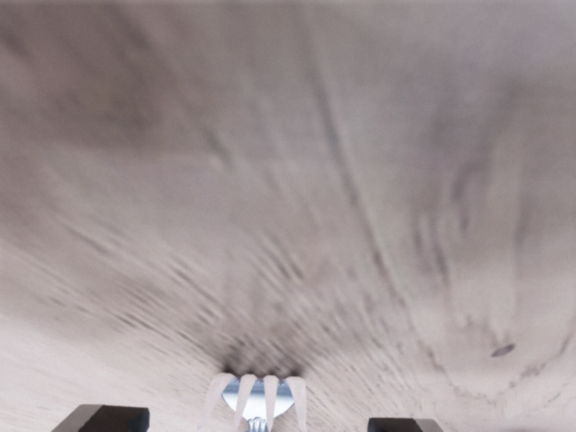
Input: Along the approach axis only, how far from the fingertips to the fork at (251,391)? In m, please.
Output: 0.026
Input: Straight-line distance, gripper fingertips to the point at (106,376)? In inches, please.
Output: 2.3
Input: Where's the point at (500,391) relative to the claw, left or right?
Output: right
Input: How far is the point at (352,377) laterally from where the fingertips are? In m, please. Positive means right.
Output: 0.028
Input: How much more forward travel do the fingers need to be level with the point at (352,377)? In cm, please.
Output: 2.2
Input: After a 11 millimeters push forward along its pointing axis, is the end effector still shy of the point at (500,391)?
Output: Yes
